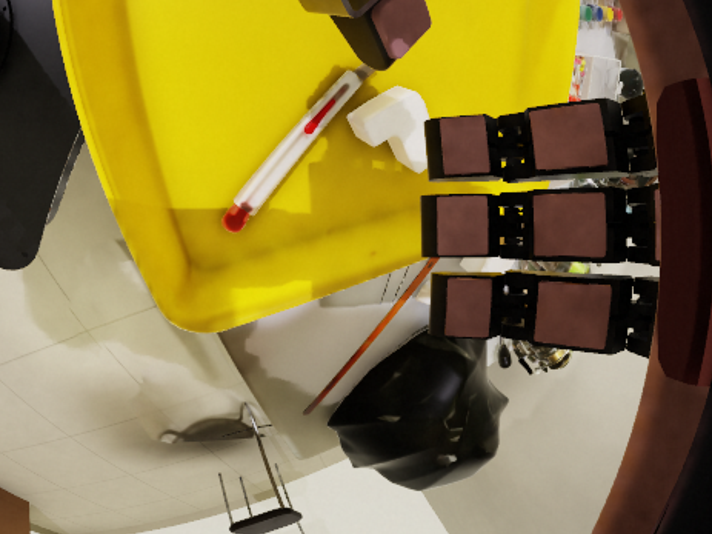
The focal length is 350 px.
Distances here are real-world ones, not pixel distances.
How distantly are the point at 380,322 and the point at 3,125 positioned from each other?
60.6 cm

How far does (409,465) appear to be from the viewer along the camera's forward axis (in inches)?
16.94

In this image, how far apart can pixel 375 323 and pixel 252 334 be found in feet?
0.470

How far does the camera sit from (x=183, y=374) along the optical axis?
4.332 feet

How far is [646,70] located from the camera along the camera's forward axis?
10mm

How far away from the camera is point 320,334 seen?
14.32 inches

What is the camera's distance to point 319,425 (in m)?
0.498

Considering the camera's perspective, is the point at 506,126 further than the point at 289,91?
No

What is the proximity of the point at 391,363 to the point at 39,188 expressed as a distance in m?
0.586

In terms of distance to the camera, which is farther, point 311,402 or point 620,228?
point 311,402

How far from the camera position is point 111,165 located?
14.2 centimetres

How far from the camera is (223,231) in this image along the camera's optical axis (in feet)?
0.787

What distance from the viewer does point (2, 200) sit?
34.7cm

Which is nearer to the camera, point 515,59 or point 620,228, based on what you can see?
point 620,228

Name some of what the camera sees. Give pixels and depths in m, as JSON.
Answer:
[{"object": "long orange strip", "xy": [411, 288], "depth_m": 0.386}, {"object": "black plastic bag", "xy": [449, 393], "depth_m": 0.391}]

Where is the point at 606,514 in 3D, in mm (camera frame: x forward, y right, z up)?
(12, 14, -13)

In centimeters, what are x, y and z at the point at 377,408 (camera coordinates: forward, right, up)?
(42.1, 2.8, -17.9)

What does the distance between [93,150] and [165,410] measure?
1.662m
